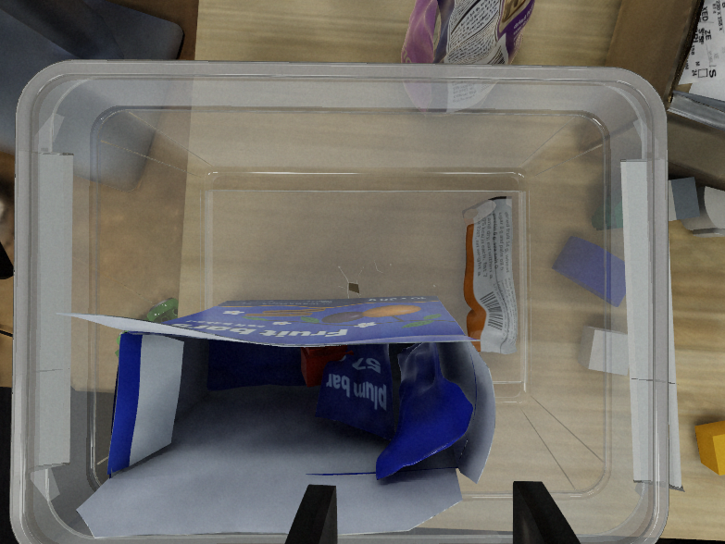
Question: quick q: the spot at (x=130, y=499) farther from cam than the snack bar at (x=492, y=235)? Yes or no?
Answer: No

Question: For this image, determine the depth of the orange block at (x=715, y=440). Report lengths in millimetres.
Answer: About 296 mm.

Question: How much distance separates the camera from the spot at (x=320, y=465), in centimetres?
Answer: About 21.5 cm.

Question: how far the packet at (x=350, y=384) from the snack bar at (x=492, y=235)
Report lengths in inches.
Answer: About 6.5 in apart.

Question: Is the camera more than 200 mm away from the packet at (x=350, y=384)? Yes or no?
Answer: Yes

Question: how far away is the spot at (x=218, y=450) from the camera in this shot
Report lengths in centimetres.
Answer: Close to 23.8 cm.

